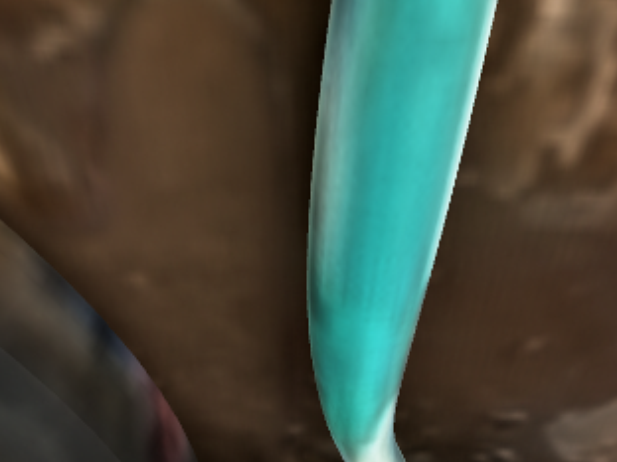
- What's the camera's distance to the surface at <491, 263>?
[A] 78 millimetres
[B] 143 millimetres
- A
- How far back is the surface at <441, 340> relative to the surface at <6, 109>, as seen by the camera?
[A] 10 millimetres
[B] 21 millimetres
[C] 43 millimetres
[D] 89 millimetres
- B
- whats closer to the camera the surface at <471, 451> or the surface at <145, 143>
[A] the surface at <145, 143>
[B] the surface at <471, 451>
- A
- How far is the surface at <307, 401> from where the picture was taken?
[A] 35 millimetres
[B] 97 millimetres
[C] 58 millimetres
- B
